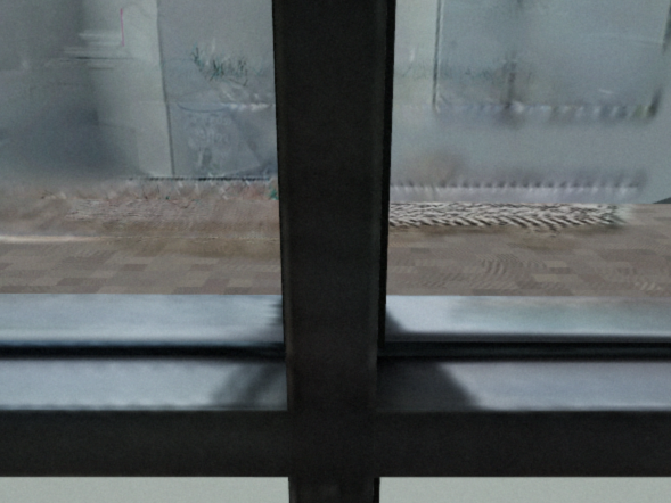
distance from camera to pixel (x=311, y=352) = 16.4 inches
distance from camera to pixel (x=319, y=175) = 14.7 inches
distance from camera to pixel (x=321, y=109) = 14.1 inches
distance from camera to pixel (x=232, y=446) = 17.6 inches
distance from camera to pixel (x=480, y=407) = 17.2 inches
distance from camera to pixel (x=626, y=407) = 17.2 inches
